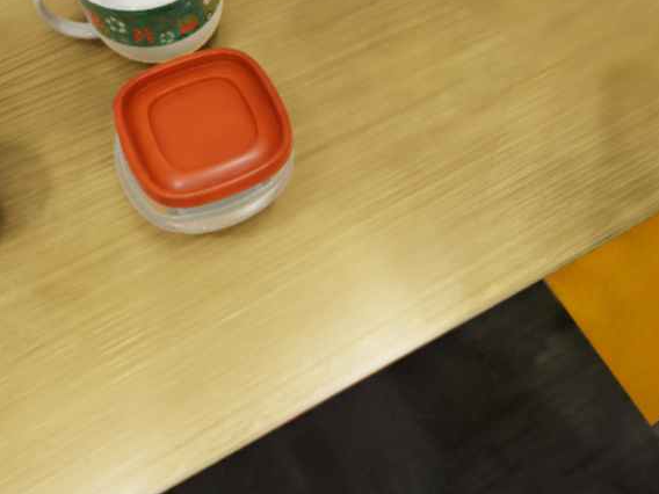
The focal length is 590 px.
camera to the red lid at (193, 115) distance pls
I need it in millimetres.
403 mm
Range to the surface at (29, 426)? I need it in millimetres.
408 mm
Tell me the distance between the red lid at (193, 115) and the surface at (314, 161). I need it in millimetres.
119 mm
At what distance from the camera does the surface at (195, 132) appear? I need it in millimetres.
398 mm
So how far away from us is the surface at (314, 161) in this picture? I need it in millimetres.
486 mm
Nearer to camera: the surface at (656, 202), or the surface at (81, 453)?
the surface at (81, 453)
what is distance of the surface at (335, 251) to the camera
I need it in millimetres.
462 mm
